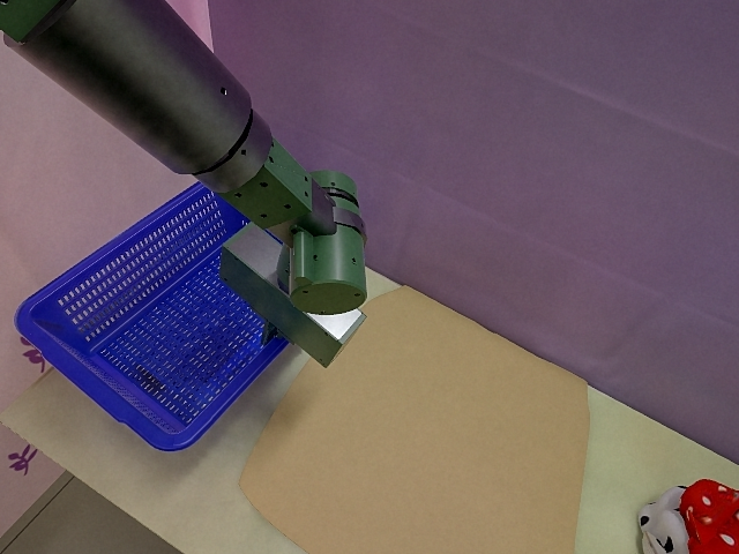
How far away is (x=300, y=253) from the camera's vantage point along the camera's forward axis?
32.8cm

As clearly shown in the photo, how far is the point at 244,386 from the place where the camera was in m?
0.549

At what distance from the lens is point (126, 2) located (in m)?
0.199

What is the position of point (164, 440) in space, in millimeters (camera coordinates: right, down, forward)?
(-203, 162, 504)

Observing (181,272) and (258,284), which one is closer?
(258,284)

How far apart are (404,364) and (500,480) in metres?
0.204

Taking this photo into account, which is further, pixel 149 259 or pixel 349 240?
pixel 149 259

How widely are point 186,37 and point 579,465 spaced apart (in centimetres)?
71.4

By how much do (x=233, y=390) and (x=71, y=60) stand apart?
40.2 centimetres

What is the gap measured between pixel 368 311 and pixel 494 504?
0.326m

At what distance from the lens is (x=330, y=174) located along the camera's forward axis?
0.373 m

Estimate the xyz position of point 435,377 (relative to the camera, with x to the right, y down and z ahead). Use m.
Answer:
(0.098, 0.150, 0.754)

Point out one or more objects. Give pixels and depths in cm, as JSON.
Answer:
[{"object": "blue plastic basket", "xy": [113, 397], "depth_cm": 52.4}]

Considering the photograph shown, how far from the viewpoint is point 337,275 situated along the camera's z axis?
1.088ft

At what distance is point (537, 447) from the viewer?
28.17 inches

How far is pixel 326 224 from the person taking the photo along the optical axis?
33.7 centimetres

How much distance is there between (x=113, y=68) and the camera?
206mm

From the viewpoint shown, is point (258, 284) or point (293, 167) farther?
point (258, 284)
